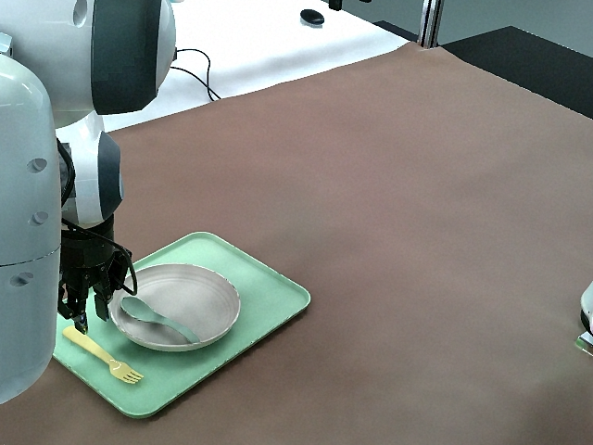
From the camera's viewpoint, the closer of point <529, 427> and the small black oval disc at <320, 19> is point <529, 427>.
Between point <247, 107> and point <515, 426>, the greater distance from the camera belongs to point <247, 107>.
The range from the camera to point <104, 257> is 104.3 cm.
